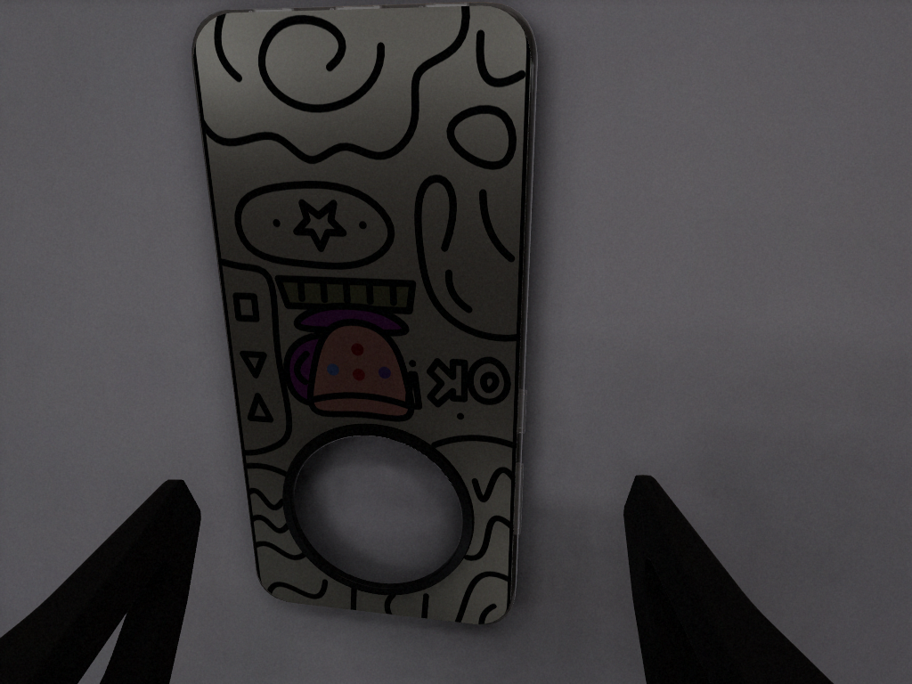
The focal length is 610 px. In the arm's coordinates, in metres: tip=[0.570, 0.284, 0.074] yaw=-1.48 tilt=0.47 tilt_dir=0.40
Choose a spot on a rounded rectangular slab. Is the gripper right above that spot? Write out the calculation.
Rounded rectangular slab: pixel (321, 199)
Where the gripper would land: (441, 413)
Error right in the image ≈ -0.029 m
Error up in the image ≈ 0.055 m
Image right, in the arm's axes = (cos(yaw), sin(yaw)) = (cos(-1.48), sin(-1.48)) = (0.091, -0.996)
Image up, in the arm's axes = (-sin(yaw), cos(yaw)) = (0.996, 0.091)
Move = error right × image right + error up × image up = -0.029 × (0.091, -0.996) + 0.055 × (0.996, 0.091) = (0.052, 0.034) m
Goal = tip + move = (0.570, 0.284) + (0.052, 0.034) = (0.622, 0.318) m
Length of the move = √(0.052² + 0.034²) = 0.062 m
Lined up (within 0.02 m)? 0.062 ≥ 0.02, so no
